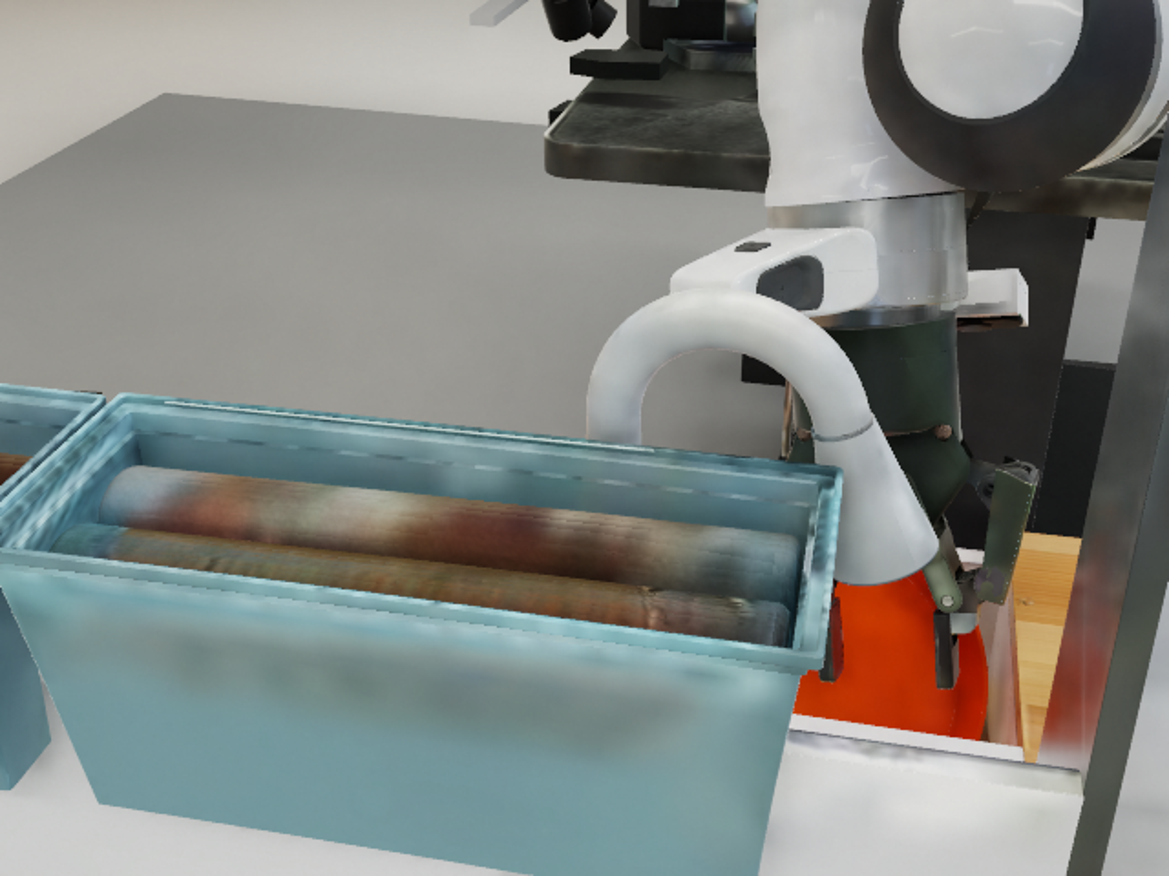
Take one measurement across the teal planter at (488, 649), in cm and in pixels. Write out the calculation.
Actual span ~ 24.8 cm
Endpoints: (5, 597), (799, 683)
Span in the image = sqrt((799 - 5)**2 + (683 - 597)**2) = 799 px
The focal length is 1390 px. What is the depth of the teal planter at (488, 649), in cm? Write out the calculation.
Depth = focal length * actual span / span in the image = 1390 * 24.8 / 799 = 43.1 cm
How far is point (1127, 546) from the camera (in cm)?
39.2
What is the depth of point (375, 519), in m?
0.459
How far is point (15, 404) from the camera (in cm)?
51.0
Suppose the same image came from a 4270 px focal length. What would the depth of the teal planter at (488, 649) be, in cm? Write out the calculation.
Depth = focal length * actual span / span in the image = 4270 * 24.8 / 799 = 132.5 cm
